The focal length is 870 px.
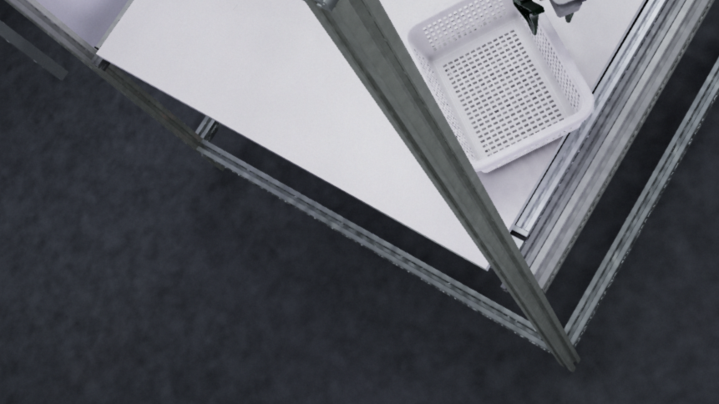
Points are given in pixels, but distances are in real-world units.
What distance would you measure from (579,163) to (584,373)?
0.78 metres

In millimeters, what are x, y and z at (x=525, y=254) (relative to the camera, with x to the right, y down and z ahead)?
(310, 97, 1633)

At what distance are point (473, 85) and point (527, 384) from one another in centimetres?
90.1

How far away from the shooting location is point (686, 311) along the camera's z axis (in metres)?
2.20

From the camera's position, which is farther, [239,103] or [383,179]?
[239,103]

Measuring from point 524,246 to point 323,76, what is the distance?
57.3cm

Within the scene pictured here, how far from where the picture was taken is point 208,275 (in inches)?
105.63

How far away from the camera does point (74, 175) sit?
9.795 feet

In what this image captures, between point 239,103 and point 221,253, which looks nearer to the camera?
point 239,103

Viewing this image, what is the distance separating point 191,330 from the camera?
8.656ft

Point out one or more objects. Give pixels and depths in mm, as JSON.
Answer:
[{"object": "white plastic basket", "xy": [483, 34], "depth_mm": 1774}]

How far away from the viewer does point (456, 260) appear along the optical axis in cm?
244.2

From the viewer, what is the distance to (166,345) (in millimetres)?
2649

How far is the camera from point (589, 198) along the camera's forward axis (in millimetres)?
1629

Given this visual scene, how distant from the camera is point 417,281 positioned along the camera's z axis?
245.8 cm

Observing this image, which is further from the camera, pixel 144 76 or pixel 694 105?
pixel 694 105

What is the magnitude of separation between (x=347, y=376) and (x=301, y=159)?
0.84 metres

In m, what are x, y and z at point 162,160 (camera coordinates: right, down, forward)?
(-0.651, -0.137, 2.887)
